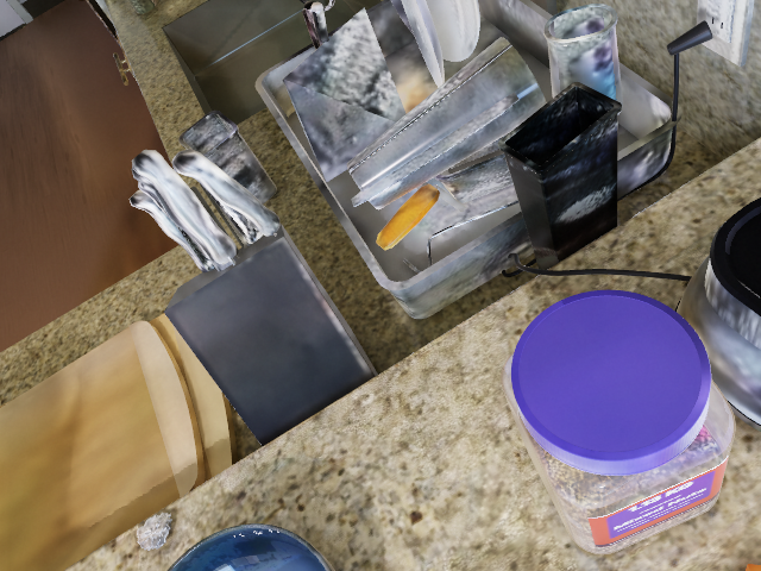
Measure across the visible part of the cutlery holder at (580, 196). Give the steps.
Actual size ≈ 10.6 cm
Edge pixels: (515, 191), (618, 156)
Size in pixels = √((618 - 515)² + (191 - 156)²) = 109 px
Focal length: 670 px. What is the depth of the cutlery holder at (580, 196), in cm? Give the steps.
Distance = focal length × actual size / size in pixels = 670 × 10.6 / 109 = 65.2 cm
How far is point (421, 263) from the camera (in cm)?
85.6
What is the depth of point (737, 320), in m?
0.47
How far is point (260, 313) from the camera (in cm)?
66.4
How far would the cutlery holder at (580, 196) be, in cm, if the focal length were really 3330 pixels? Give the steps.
Distance = focal length × actual size / size in pixels = 3330 × 10.6 / 109 = 323.8 cm
